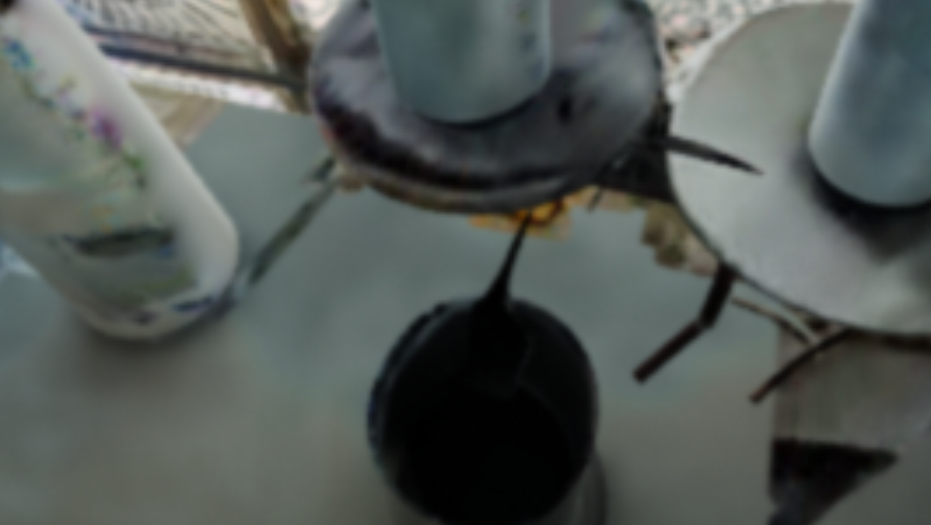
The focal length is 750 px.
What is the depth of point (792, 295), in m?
0.204
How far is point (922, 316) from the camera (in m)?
0.198
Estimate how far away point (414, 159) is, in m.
0.239
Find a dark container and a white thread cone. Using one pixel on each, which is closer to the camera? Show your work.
Dark container: at (526, 474), depth: about 30.1 cm
White thread cone: at (8, 50), depth: about 21.9 cm
Compare the depths: 21.9 < 30.1
Closer: white thread cone
